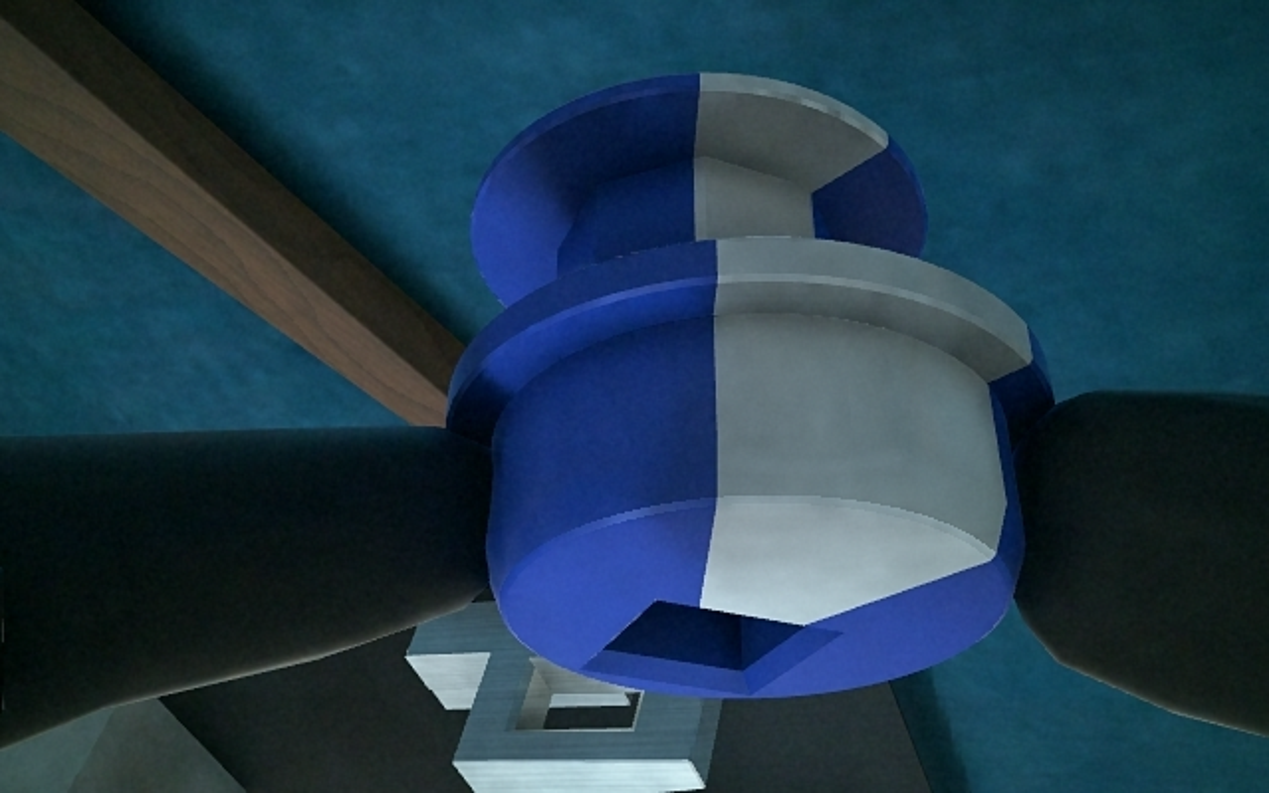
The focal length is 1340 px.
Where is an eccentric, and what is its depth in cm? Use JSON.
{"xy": [679, 536], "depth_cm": 7.2}
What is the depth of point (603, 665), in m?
0.090
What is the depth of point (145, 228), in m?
0.162
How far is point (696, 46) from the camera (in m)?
0.143
